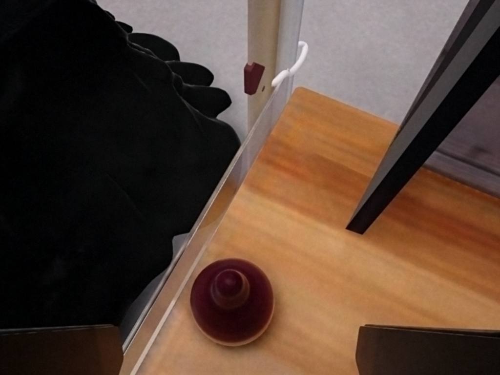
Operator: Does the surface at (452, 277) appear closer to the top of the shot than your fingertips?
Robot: Yes.
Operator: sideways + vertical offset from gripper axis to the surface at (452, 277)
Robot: Aligning the claw with the surface at (452, 277) in the tool frame takes 3.4 inches to the right and 1.0 inches down.
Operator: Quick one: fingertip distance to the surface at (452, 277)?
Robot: The Euclidean distance from the gripper fingertips to the surface at (452, 277) is 4.2 inches.
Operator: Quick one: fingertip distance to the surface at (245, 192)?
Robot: The Euclidean distance from the gripper fingertips to the surface at (245, 192) is 3.5 inches.
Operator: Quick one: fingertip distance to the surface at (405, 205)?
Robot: The Euclidean distance from the gripper fingertips to the surface at (405, 205) is 4.3 inches.
